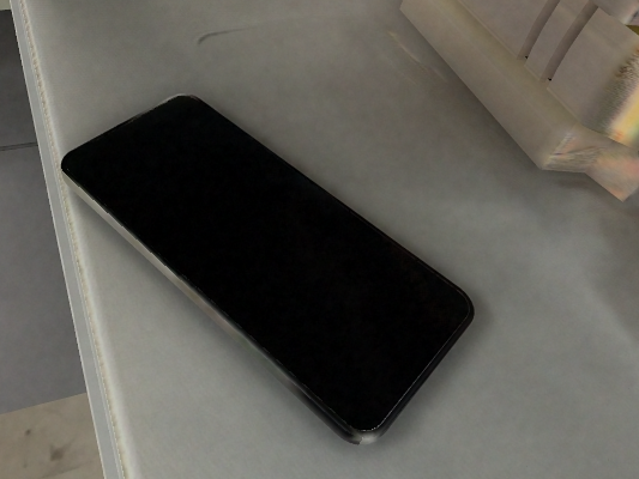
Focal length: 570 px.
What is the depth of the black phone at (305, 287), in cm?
23.7
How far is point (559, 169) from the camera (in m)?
0.285
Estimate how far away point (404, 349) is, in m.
0.204
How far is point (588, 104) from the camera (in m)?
0.250
